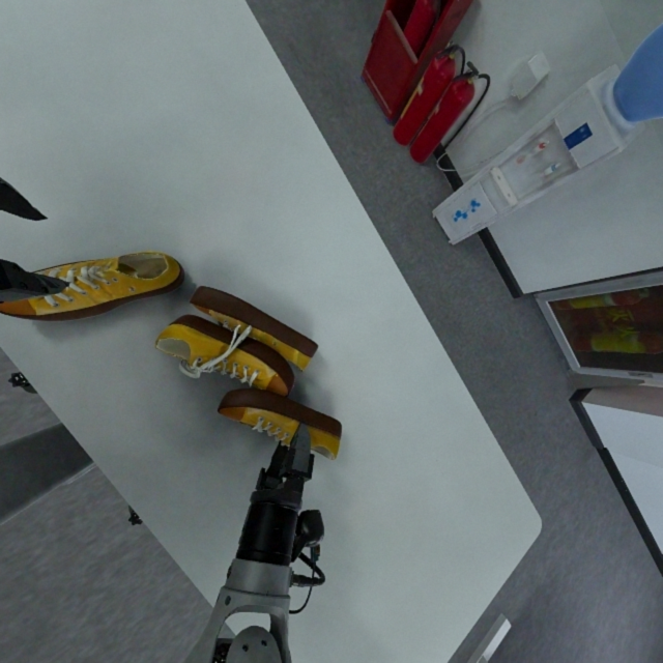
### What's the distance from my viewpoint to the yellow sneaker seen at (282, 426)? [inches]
14.3 inches

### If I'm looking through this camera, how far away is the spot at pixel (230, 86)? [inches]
17.6 inches

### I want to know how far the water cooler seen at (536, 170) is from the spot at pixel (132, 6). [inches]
59.0 inches

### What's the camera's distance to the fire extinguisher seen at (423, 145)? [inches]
54.4 inches

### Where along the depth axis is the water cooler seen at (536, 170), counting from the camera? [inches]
39.9 inches

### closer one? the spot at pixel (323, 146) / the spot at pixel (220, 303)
The spot at pixel (220, 303)

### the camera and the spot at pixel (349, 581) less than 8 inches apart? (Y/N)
N

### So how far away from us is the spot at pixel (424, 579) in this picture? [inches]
19.8 inches

